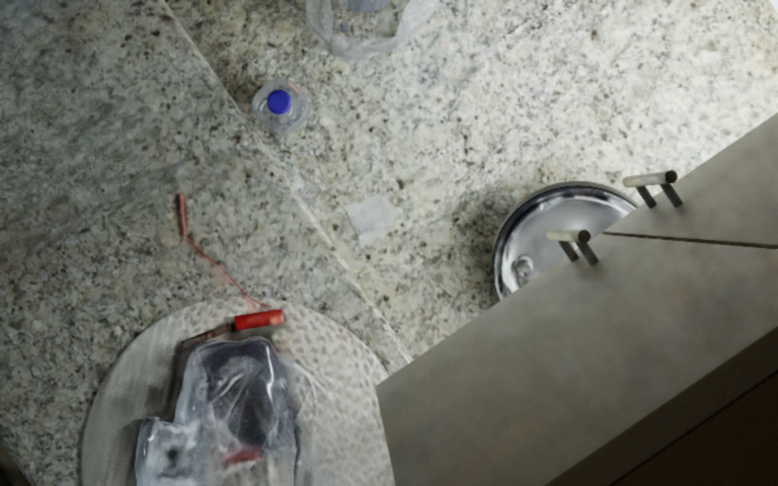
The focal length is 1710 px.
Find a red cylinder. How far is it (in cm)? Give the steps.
Location: (267, 317)
Opposite edges: (235, 323), (283, 315)
Span in pixels = √((283 − 235)² + (323 − 315)²) = 49 px
True span ≈ 6.3 cm
Depth = focal length × true span ÷ span in pixels = 1710 × 6.3 ÷ 49 = 219.9 cm
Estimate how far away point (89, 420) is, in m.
2.20
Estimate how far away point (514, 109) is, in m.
2.34
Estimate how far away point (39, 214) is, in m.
2.20
